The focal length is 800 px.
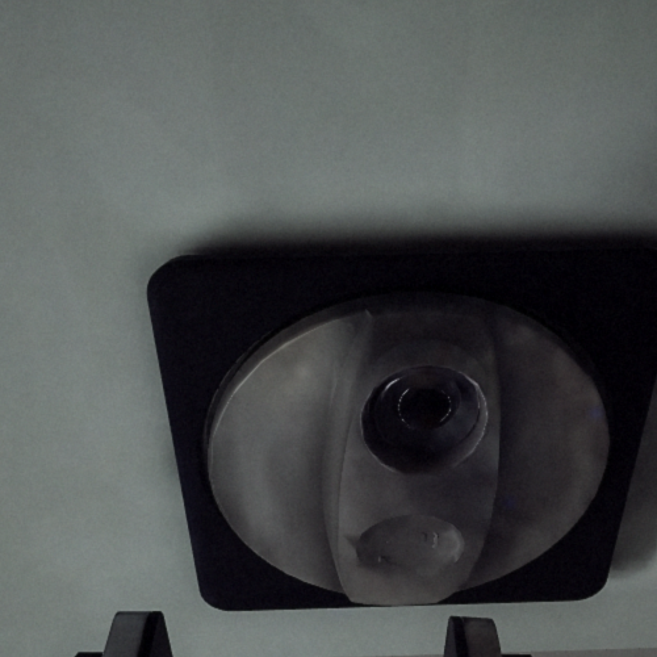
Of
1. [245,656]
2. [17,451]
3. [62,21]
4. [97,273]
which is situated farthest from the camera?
[245,656]

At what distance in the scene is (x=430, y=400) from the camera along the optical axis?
130 millimetres

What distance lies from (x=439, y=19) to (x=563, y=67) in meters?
0.02

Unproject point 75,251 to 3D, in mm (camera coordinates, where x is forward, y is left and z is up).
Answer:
(130, 41, 12)

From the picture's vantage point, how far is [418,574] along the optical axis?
15.0 centimetres

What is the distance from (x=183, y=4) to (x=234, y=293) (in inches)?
1.73

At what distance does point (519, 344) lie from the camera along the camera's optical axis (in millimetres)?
132

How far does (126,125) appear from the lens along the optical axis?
118 millimetres

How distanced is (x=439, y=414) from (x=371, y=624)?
0.258 ft

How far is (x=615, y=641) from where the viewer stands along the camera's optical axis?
19.0 centimetres

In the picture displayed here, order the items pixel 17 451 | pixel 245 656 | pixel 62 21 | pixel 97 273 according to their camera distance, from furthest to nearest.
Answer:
pixel 245 656 → pixel 17 451 → pixel 97 273 → pixel 62 21

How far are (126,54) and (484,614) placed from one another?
14.1cm

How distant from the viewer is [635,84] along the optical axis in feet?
0.38

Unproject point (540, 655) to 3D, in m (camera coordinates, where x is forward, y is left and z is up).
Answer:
(0.192, -0.051, -0.078)

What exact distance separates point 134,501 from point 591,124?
0.11 metres

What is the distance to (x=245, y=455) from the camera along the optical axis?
0.481 feet

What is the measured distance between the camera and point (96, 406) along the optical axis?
0.487 ft

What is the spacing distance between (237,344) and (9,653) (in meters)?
0.11

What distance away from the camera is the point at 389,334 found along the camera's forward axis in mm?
127

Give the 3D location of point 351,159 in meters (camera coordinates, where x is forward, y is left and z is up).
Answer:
(0.121, -0.004, 0.026)

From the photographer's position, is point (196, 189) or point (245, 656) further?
point (245, 656)

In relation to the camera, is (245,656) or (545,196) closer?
(545,196)

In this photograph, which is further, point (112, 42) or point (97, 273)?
point (97, 273)
